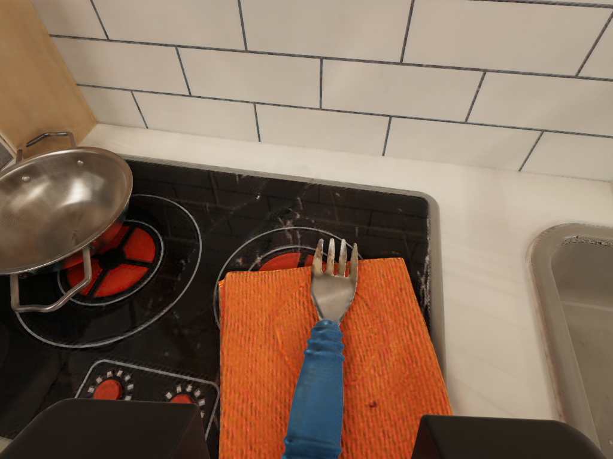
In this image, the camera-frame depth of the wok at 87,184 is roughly two hundred forty-nine millimetres.
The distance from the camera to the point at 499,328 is one hundred ninety-three millimetres.
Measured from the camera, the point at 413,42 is two hundred ten millimetres away.
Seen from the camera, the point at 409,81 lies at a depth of two hundred twenty-nine millimetres.
